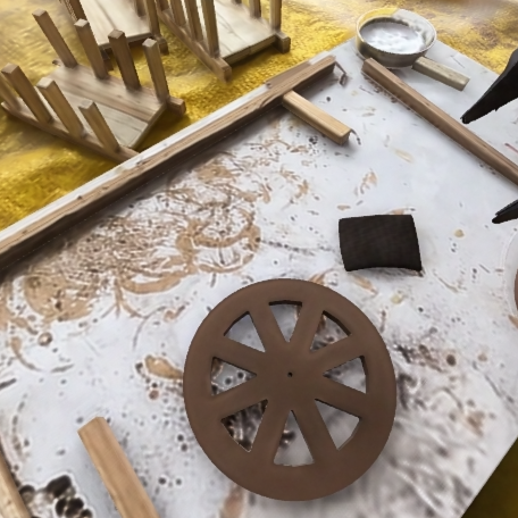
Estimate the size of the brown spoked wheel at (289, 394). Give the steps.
Actual span: about 12.9 cm
Endpoints: (289, 278), (289, 500)
Apparent span = 500 - 278 = 222 px
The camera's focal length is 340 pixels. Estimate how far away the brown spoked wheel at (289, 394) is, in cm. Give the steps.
Distance = focal length * actual span / apparent span = 340 * 12.9 / 222 = 19.8 cm
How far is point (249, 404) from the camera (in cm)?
19.8
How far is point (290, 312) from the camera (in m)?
0.232
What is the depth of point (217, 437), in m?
0.191
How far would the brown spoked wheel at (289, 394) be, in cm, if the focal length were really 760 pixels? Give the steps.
Distance = focal length * actual span / apparent span = 760 * 12.9 / 222 = 44.2 cm
